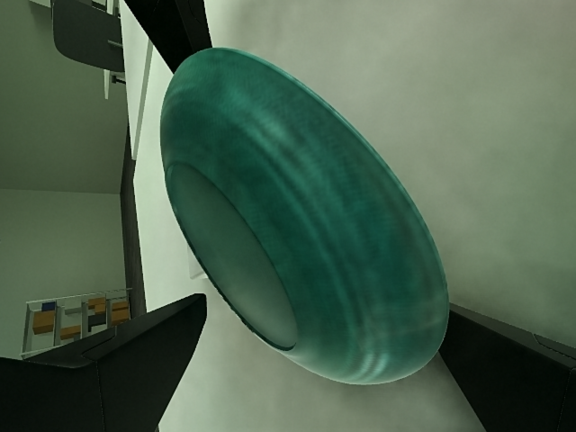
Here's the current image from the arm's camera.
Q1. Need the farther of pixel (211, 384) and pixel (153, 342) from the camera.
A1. Pixel (211, 384) is more distant.

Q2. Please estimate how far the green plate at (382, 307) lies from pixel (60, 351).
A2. About 0.079 meters, straight-line.

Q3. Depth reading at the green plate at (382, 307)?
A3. The green plate at (382, 307) sits about 0.080 meters away.

